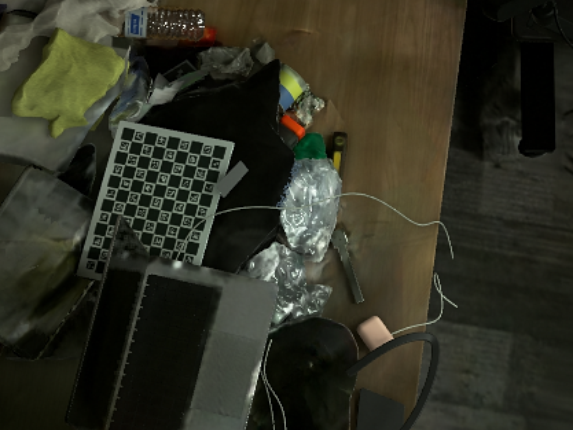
Let me know the depth of the laptop at (194, 340). I need it in m. Reply in plain English.
I'd say 3.42 metres.

is the clear plastic bag at (296, 225) closer than 5 metres to the camera
True or false?
True

Estimate depth: the white cloth at (7, 47). I need it in m. Reply in plain English.
About 3.65 metres from the camera.

Could you estimate how far the spot at pixel (246, 414) is from the camera in m? Reply in plain English.
About 3.39 metres from the camera.

Estimate the camera's range to the shallow case at (17, 246). I need it in m. Reply in plain English.
About 3.49 metres.

